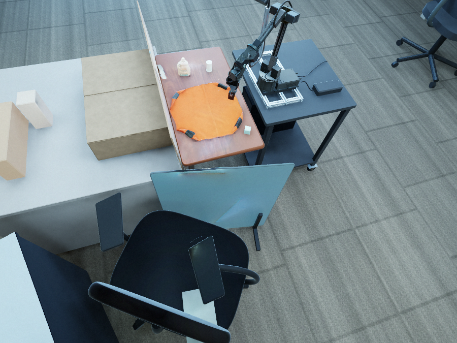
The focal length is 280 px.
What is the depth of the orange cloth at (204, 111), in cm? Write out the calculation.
Physical size ≈ 30.3 cm
Edges: (173, 119), (239, 103)
Apparent size = sqrt((239 - 173)^2 + (119 - 103)^2) = 68 px
Depth = focal length * physical size / apparent size = 280 * 30.3 / 68 = 124.8 cm
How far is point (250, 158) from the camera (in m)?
1.862
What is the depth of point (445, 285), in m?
1.666
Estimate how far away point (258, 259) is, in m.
1.674
